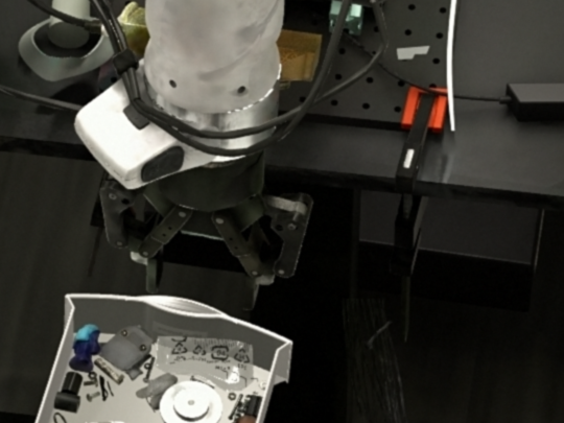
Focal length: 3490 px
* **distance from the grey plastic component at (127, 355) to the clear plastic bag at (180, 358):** 0.04 meters
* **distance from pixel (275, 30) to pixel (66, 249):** 1.49 meters
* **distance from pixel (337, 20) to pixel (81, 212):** 1.52 meters
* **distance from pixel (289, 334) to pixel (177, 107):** 0.91 meters
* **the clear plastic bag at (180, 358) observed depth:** 2.47 meters
